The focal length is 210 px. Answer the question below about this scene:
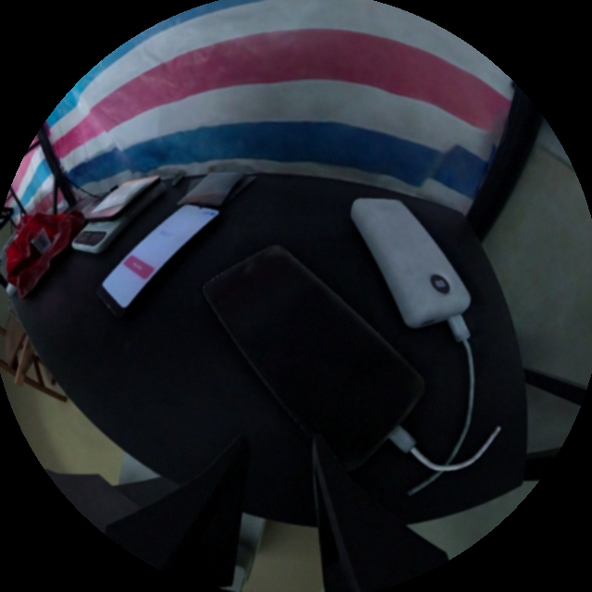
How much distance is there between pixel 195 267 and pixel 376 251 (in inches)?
6.67

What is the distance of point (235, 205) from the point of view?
9.77 inches

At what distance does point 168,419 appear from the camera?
109mm

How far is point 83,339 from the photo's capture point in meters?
0.14

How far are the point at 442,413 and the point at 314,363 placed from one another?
0.345 feet

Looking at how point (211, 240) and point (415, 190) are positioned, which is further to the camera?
point (415, 190)

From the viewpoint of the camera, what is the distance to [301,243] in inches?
8.00

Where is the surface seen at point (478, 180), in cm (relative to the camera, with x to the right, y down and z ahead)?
(30.4, -19.1, 21.8)

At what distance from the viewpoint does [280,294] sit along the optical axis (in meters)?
0.15

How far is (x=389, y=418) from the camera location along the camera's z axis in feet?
0.34

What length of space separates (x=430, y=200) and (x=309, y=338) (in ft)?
1.06

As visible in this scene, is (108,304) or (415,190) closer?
(108,304)

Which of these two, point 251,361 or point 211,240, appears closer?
point 251,361

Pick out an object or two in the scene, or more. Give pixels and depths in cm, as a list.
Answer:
- white power bank (427, 274): 14.1 cm
- black phone (275, 309): 14.7 cm
- digital kitchen scale (104, 235): 20.8 cm

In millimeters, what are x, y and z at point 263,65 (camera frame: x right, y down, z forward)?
(-37, -263, 133)

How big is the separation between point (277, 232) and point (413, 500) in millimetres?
262

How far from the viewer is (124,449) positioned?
89 millimetres

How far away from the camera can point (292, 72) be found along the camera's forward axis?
0.14 m
